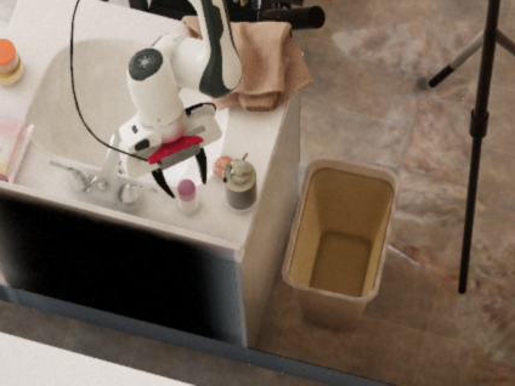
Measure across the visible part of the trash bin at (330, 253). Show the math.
Real size ≈ 21.7 cm
Edge pixels: (291, 232), (386, 253)
Apparent size = √((386 - 291)² + (253 - 232)²) = 97 px
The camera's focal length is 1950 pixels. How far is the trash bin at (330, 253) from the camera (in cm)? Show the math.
Distance from the camera = focal length × real size / apparent size = 1950 × 21.7 / 97 = 436.2 cm
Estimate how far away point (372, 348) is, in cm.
472.1
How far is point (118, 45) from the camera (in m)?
4.08
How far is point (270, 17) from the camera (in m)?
4.45
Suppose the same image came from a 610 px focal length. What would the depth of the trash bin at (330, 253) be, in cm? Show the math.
Distance from the camera = focal length × real size / apparent size = 610 × 21.7 / 97 = 136.5 cm
